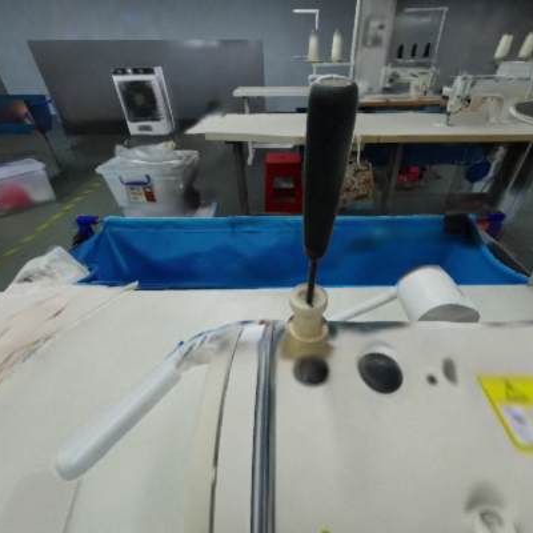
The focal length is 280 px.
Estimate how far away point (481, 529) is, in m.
0.09
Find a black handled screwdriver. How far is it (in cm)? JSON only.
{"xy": [331, 169], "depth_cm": 6.7}
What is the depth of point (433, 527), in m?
0.09
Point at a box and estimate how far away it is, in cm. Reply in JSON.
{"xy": [155, 193], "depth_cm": 154.2}
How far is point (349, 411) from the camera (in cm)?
10.0
